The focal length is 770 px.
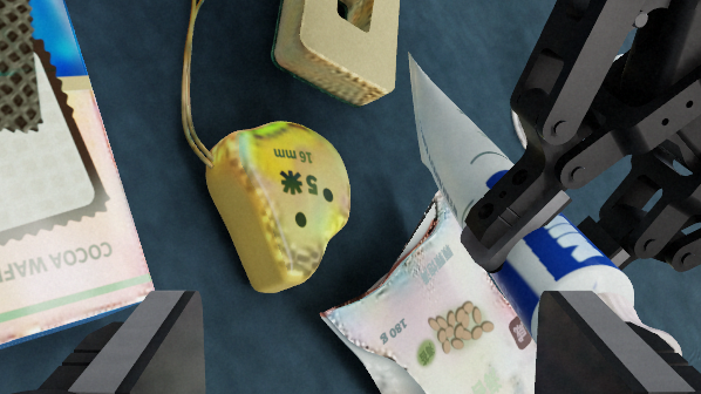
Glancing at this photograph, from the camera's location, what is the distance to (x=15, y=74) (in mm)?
283

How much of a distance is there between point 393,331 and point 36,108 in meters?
0.205

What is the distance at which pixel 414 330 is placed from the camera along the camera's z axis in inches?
15.84

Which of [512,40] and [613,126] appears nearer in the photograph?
[613,126]

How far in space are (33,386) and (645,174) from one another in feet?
0.819

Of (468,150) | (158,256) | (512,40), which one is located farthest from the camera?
(512,40)

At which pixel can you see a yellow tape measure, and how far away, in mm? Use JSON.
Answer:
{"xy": [306, 181], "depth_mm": 380}

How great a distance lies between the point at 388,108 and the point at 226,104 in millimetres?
126

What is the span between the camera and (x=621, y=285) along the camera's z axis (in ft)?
0.779

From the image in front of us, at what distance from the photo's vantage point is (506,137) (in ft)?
1.899

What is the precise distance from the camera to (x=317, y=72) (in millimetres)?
441

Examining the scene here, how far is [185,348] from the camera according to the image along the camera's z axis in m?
0.106

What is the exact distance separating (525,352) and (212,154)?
0.695ft

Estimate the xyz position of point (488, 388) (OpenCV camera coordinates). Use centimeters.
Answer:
(7.6, 10.6, 42.6)

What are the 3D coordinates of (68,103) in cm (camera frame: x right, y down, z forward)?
(-10.8, -3.6, 29.4)

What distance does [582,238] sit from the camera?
0.825ft

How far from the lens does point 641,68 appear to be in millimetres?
246

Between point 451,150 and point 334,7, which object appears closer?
point 451,150
